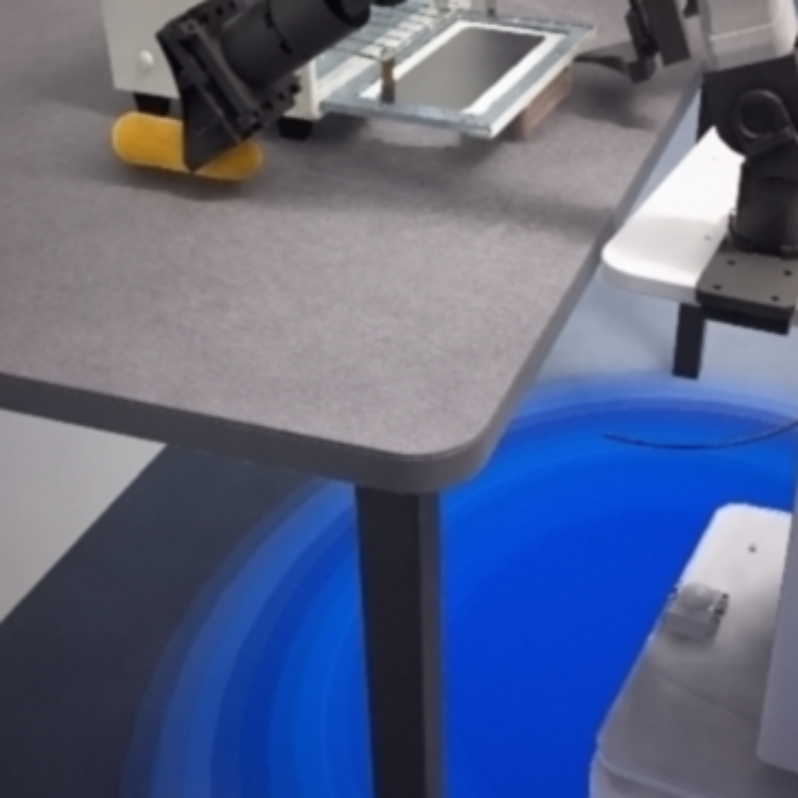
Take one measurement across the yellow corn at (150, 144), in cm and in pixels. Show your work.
True size ≈ 3.8 cm
Opposite edges: (148, 164), (155, 117)
Apparent size = √((155 − 148)² + (164 − 117)²) = 48 px
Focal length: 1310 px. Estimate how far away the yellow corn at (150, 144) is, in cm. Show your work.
Depth = focal length × true size / apparent size = 1310 × 3.8 / 48 = 103.7 cm
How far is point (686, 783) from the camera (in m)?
1.35
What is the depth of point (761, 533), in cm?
169.4
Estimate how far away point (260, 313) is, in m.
0.90
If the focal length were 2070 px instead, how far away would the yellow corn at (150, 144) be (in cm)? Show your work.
Depth = focal length × true size / apparent size = 2070 × 3.8 / 48 = 163.9 cm
